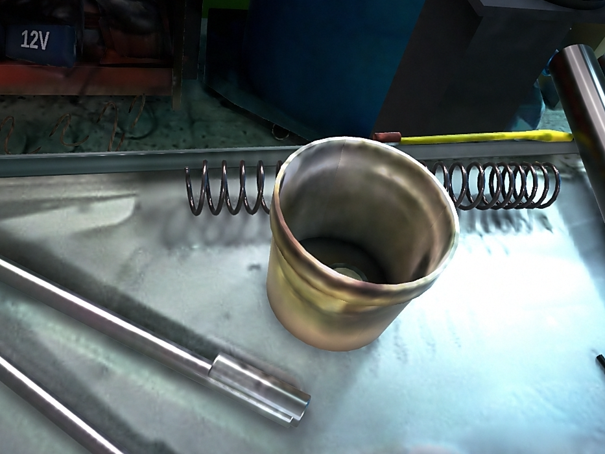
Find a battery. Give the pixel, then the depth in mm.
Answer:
(55, 23), 1202 mm

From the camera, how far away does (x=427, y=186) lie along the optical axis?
295 mm

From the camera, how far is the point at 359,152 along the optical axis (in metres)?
0.303

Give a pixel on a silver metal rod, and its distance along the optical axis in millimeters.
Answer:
(84, 434), 247 millimeters

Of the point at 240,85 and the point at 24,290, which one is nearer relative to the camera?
the point at 24,290

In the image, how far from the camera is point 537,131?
43.3cm

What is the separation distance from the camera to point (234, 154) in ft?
1.204

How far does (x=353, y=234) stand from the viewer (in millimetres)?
348

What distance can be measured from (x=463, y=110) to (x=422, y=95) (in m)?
0.062

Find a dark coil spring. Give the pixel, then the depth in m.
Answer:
(498,190), 0.376 m

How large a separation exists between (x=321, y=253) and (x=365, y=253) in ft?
0.095

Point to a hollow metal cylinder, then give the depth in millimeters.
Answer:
[388, 198], 318 millimeters

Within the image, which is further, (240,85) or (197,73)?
(197,73)

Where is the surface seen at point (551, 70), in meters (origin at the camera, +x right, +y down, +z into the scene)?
(0.210, -0.132, 0.473)

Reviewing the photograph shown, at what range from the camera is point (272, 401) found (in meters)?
0.269

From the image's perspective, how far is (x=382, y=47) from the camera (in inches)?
45.39

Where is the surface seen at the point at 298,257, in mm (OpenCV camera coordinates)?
(-2, 14, 248)

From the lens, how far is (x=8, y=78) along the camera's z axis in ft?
4.192

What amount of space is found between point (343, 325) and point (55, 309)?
0.146 metres

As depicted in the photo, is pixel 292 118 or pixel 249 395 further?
pixel 292 118

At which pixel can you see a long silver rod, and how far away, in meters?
[55,296], 0.282 meters

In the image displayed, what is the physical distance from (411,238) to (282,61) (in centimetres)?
105.0
